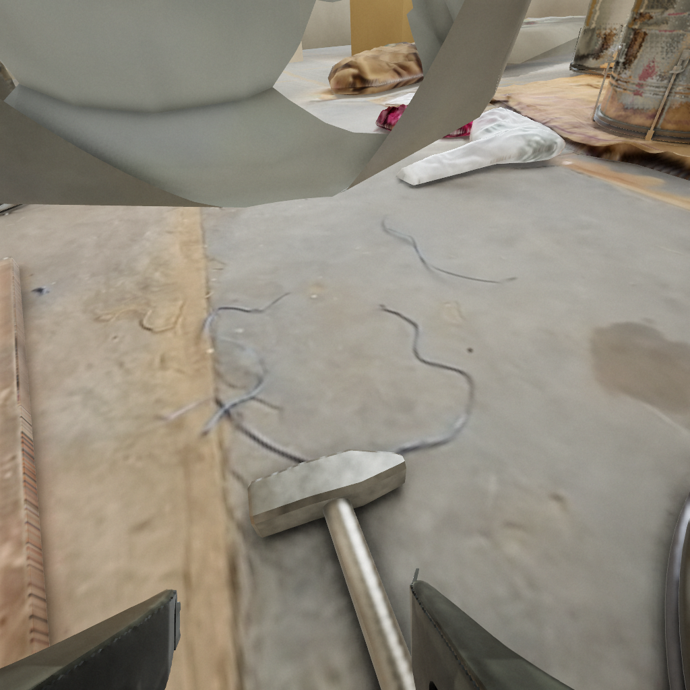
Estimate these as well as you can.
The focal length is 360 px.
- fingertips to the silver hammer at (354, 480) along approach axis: 10.8 centimeters.
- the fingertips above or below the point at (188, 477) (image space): Below.
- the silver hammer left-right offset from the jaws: Right 1.7 centimeters.
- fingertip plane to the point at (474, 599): 8.6 centimeters.
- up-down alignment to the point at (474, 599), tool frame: Down 6.2 centimeters.
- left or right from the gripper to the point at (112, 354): Left.
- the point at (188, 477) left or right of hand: Left.
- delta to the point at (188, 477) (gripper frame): Left 8.7 centimeters, down 2.6 centimeters, forward 14.1 centimeters.
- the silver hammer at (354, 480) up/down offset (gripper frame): Down 1.4 centimeters.
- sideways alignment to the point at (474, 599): Right 7.3 centimeters.
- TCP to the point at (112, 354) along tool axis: 23.5 centimeters.
